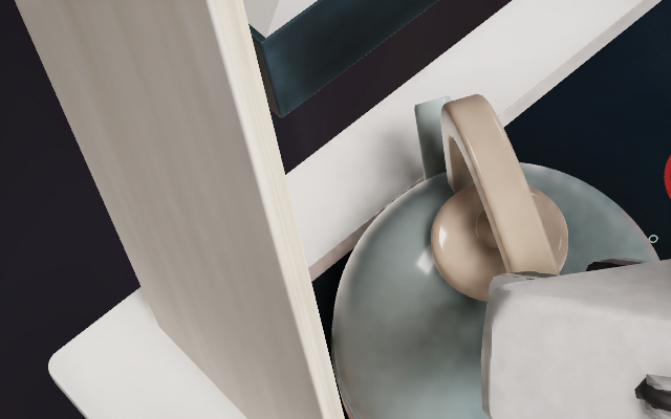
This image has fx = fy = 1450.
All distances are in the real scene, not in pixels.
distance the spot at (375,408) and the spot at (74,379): The distance from the spot at (375,408) to the spot at (74,379) is 138 millimeters.
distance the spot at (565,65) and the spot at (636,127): The distance from the spot at (565,65) to the spot at (636,127) is 45 millimeters.
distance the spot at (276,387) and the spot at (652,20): The distance from the spot at (276,387) to the spot at (652,20) is 273 millimeters.
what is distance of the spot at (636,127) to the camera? The camera depth at the spot at (636,127) is 619 millimeters.
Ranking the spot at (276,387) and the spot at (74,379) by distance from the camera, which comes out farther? Between the spot at (276,387) and the spot at (74,379), the object deeper in the scene is the spot at (74,379).
